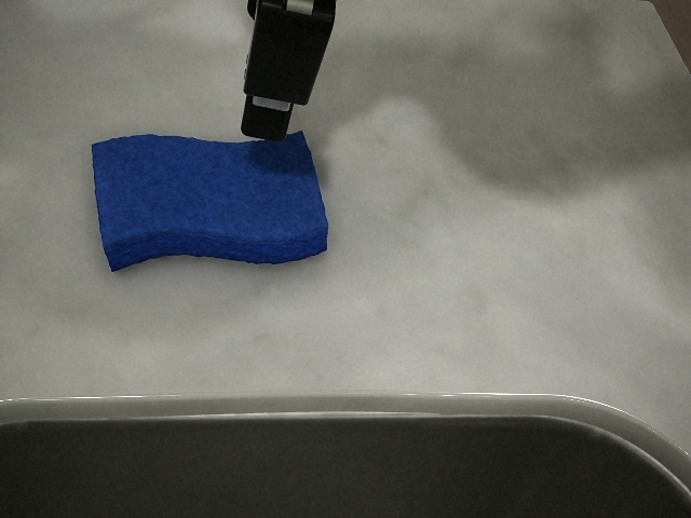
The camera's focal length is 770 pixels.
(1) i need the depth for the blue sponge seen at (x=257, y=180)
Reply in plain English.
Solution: Its depth is about 39.5 centimeters.
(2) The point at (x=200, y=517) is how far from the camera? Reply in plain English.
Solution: Depth: 44.5 centimeters.
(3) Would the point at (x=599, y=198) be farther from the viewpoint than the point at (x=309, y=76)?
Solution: Yes
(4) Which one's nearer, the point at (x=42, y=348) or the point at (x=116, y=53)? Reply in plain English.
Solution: Going with the point at (x=42, y=348).
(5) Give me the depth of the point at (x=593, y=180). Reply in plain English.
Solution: Approximately 47.5 centimeters.
